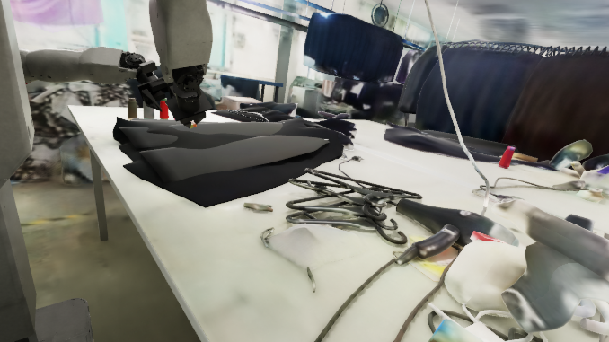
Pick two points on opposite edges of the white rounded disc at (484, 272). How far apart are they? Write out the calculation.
Actual size ≈ 13.2 cm
Endpoints: (472, 309), (497, 238)
Apparent size = √((497 - 472)² + (309 - 238)²) = 75 px
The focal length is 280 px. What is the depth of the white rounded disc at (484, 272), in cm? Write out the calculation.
Distance = focal length · actual size / apparent size = 280 · 13.2 / 75 = 49.3 cm
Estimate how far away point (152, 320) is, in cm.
126.5
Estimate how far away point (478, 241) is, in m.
0.50
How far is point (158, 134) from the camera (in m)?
1.04
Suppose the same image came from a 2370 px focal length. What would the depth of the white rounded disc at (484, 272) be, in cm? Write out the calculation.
Distance = focal length · actual size / apparent size = 2370 · 13.2 / 75 = 417.1 cm
